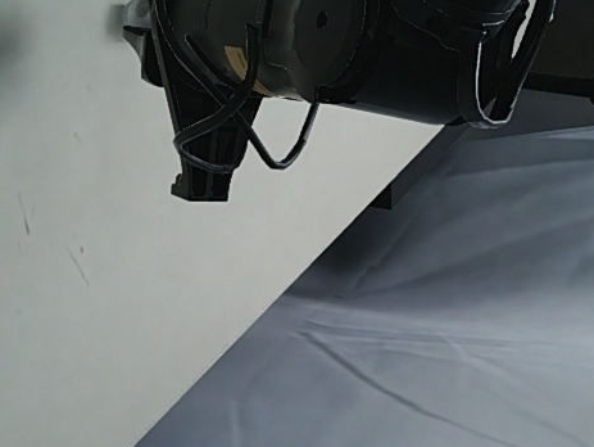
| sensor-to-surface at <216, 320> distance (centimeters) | 95.4 |
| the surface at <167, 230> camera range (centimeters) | 87.7 |
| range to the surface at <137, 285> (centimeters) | 85.5 |
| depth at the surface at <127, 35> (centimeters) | 70.9 |
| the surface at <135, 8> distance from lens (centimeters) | 71.0 |
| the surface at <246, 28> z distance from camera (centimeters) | 55.5 |
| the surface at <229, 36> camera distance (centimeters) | 58.4 |
